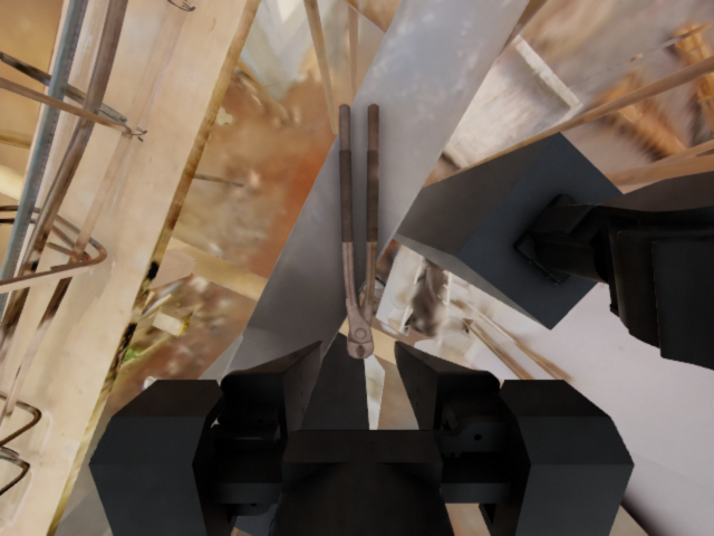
Tell me how far it is between the rebar cage located at (79,145) and the spot at pixel (338,213). -> 0.307m
From the camera, how far is the rebar cage located at (79,145)? -> 0.249m
Find the distance between the spot at pixel (306,529) and the camera. -> 0.054m
